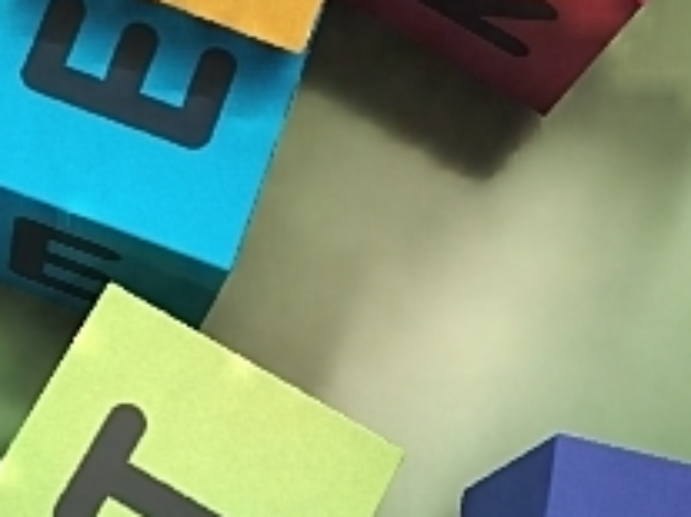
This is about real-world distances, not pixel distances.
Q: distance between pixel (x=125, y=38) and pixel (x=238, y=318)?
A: 6.2 centimeters or so.
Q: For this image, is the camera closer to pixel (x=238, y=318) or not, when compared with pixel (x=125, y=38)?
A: No.
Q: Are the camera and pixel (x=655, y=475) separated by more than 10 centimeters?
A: Yes.
